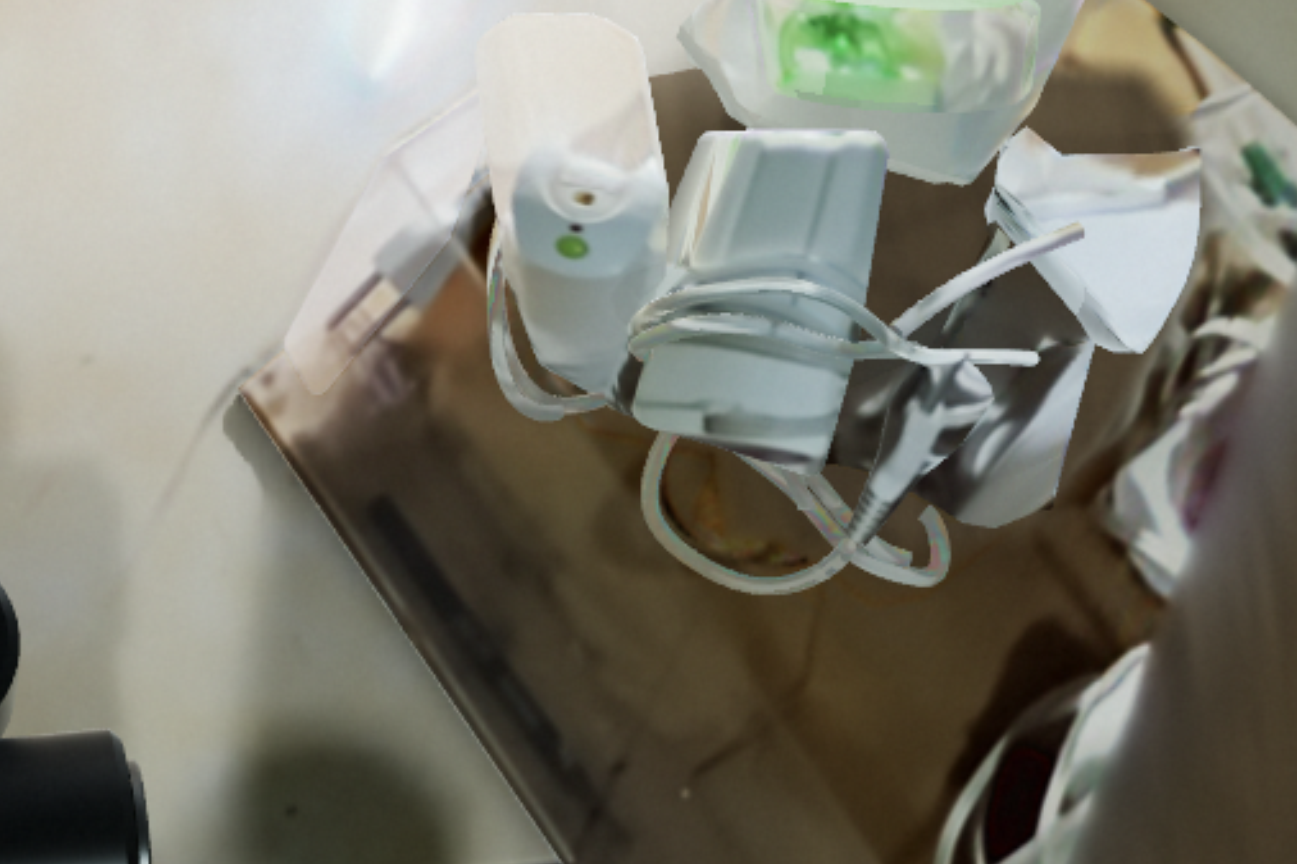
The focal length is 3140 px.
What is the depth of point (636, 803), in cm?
106.9
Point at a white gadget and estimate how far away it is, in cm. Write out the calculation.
Pixel: (601, 139)
Edge pixels: (497, 218), (668, 210)
Apparent size = sqrt((668 - 497)^2 + (218 - 210)^2) = 171 px
Physical size ≈ 5.5 cm
Depth = focal length * physical size / apparent size = 3140 * 5.5 / 171 = 101.0 cm
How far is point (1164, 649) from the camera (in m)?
1.13
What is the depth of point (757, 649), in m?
1.09
